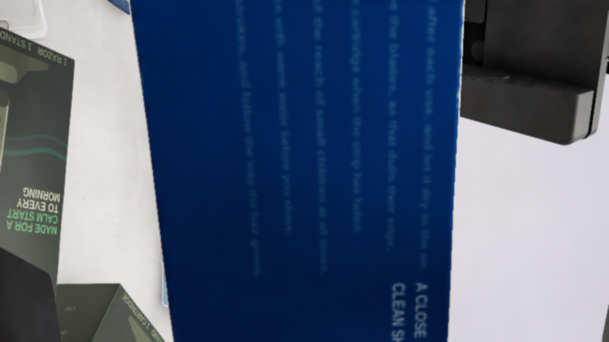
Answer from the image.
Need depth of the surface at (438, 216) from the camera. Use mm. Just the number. 82
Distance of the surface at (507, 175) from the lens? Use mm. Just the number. 802
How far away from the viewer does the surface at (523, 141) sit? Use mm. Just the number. 801
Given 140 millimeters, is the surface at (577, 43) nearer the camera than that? No.
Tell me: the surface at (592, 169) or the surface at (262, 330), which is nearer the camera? surface at (262, 330)
